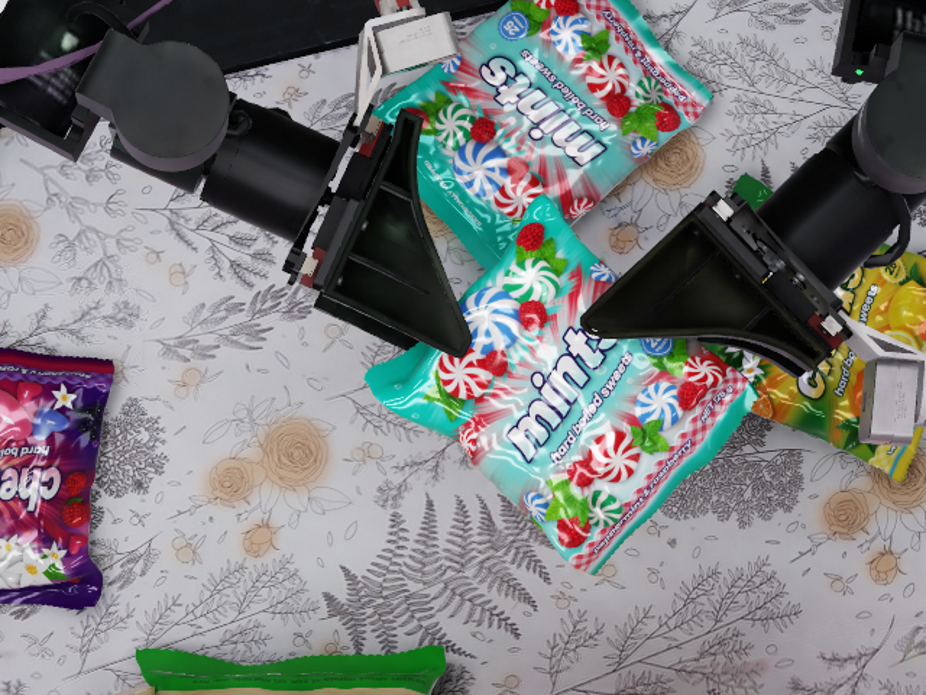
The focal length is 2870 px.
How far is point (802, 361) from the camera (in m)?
1.428
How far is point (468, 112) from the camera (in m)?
1.740
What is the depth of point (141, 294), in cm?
175.0
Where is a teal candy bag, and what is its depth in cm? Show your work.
Pixel: (589, 490)
Endpoints: (461, 296), (673, 490)
Apparent size = sqrt((673 - 461)^2 + (490 - 296)^2) = 287 px
Physical size: about 14.7 cm
Depth = focal length * physical size / apparent size = 2870 * 14.7 / 287 = 147.0 cm
